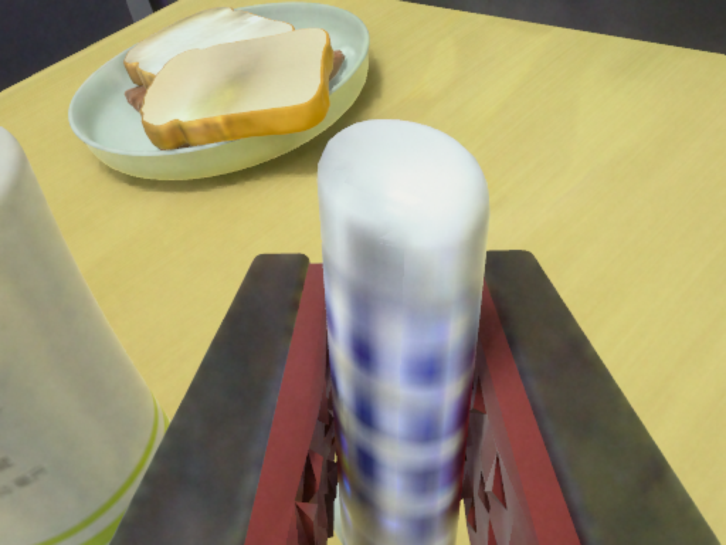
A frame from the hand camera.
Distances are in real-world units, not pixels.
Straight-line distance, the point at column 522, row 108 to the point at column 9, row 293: 35.2 cm.
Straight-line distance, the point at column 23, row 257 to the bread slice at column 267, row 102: 27.2 cm.
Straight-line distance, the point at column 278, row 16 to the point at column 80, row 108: 16.8 cm.
